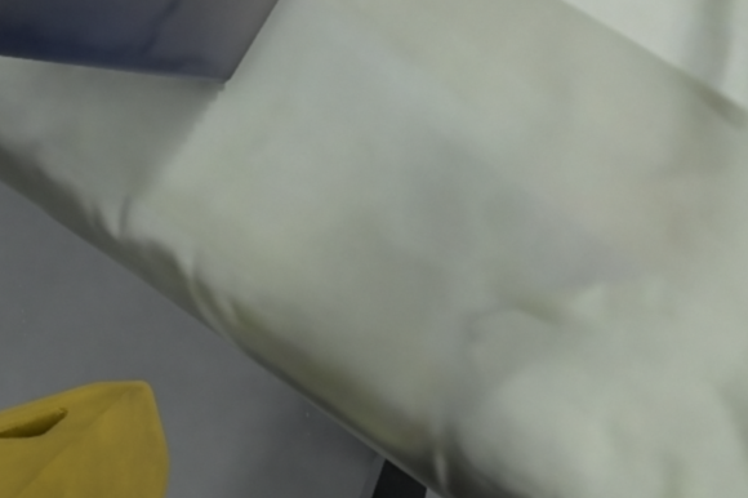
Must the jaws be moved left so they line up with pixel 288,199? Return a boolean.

true

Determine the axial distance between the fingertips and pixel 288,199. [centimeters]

Estimated 25.1 cm.

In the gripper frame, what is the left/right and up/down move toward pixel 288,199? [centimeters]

Go 7.3 cm to the left and 12.9 cm down.

